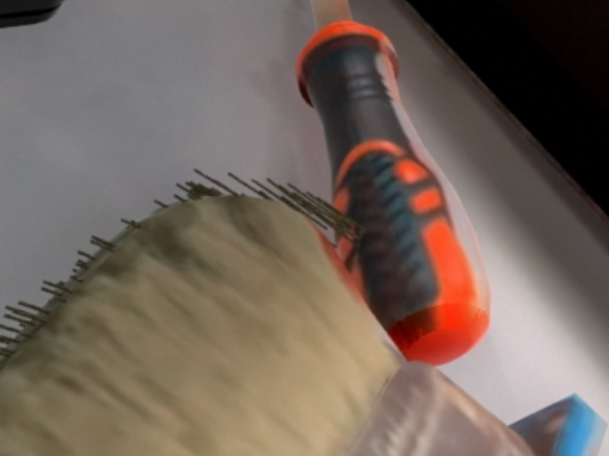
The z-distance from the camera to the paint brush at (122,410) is 15.1 centimeters.
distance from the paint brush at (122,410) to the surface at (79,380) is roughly 0.7 centimeters
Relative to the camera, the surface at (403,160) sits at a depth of 21.7 centimeters.
